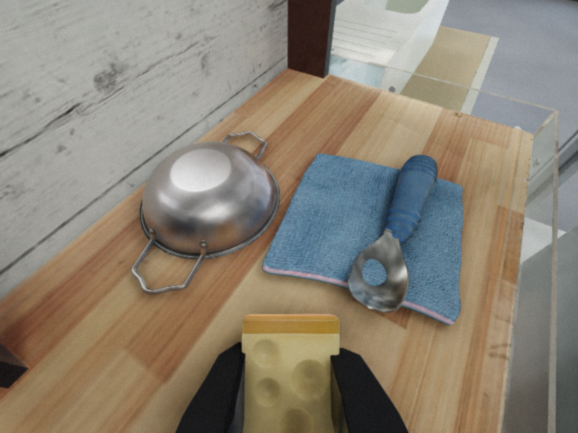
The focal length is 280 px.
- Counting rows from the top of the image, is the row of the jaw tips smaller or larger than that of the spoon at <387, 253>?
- larger
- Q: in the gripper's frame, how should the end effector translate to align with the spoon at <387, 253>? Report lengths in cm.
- right: 5.6 cm, up: 2.9 cm
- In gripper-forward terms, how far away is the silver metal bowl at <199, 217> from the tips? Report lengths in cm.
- 5.9 cm
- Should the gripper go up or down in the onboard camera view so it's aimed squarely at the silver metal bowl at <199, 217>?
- up
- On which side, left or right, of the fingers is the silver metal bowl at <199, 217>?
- left
